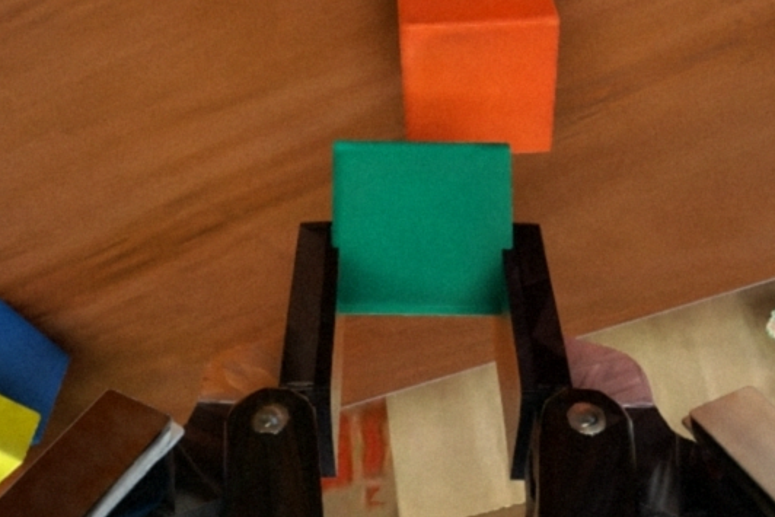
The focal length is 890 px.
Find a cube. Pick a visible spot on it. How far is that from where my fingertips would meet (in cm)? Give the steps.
Where the fingertips would meet: at (418, 260), depth ≈ 15.8 cm
Cube: at (485, 93), depth ≈ 16.8 cm
Forward = object depth - fingertip depth = 16.8 - 15.8 = 1.0 cm
Right of the fingertips ≈ 1.3 cm
Down from the fingertips ≈ -3.0 cm
Total distance = sqrt(forward^2 + right^2 + down^2) = sqrt(1.0^2 + 1.3^2 + (-3.0)^2) = 3.4 cm
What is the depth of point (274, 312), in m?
0.245
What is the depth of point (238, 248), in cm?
23.0
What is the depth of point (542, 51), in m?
0.162
